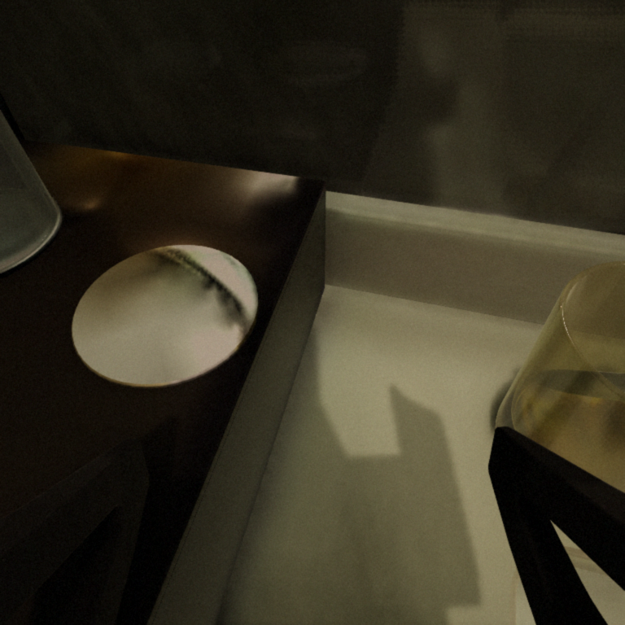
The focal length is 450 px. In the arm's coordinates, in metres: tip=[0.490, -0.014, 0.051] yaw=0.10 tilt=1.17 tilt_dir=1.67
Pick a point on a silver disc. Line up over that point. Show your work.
Silver disc: at (156, 317)
Going straight down, the gripper lands at: (318, 555)
Gap right in the image ≈ -0.058 m
Gap up in the image ≈ 0.063 m
Image right, in the arm's axes = (cos(yaw), sin(yaw)) = (cos(0.10), sin(0.10)) = (0.995, 0.100)
Image up, in the arm's axes = (-sin(yaw), cos(yaw)) = (-0.100, 0.995)
Move = gap right × image right + gap up × image up = -0.058 × (0.995, 0.100) + 0.063 × (-0.100, 0.995) = (-0.064, 0.057) m
New position = tip + move = (0.490, -0.014) + (-0.064, 0.057) = (0.426, 0.043) m
Length of the move = √((-0.064)² + 0.057²) = 0.086 m
Lined up to begin with (within 0.02 m)? 0.086 ≥ 0.02, so no
